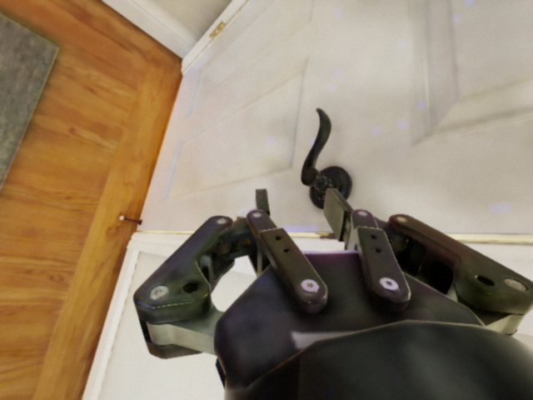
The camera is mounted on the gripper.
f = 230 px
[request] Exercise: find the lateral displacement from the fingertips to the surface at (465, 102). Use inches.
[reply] From here, 7.7 inches right.
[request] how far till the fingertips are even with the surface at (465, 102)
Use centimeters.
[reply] The surface at (465, 102) is 9.9 centimeters ahead.
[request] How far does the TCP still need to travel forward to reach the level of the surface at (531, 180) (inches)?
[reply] It's 0.5 inches.
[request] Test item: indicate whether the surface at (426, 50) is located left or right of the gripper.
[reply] right
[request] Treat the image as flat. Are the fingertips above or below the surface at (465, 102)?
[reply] In the image, the fingertips are below the surface at (465, 102).
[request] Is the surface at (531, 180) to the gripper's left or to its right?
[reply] The answer is right.
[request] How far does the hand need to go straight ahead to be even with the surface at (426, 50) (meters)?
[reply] Estimated 0.186 meters.
